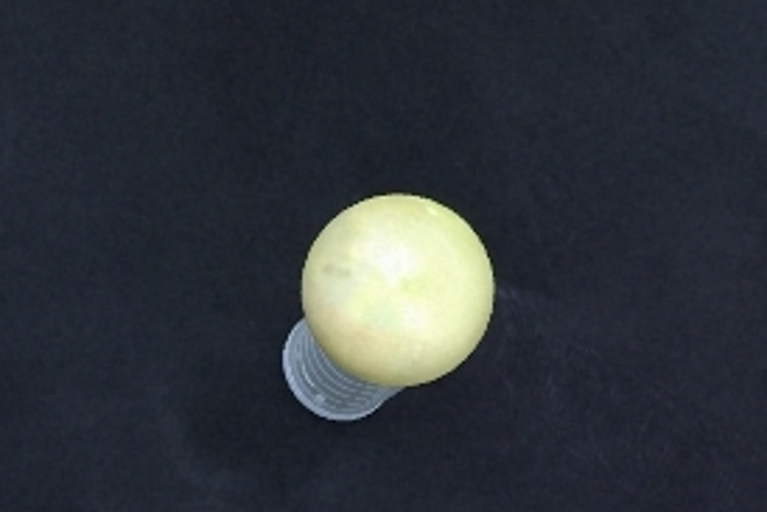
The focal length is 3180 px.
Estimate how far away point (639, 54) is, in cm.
147.6
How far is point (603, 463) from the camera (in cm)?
137.7
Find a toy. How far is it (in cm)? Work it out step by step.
Location: (404, 309)
Edges: (335, 218), (421, 382)
Size in the image = sqrt((421 - 335)**2 + (382 - 218)**2) = 185 px
Actual size ~ 7.0 cm
Depth = focal length * actual size / size in the image = 3180 * 7.0 / 185 = 120.3 cm
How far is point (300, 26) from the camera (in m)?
1.423
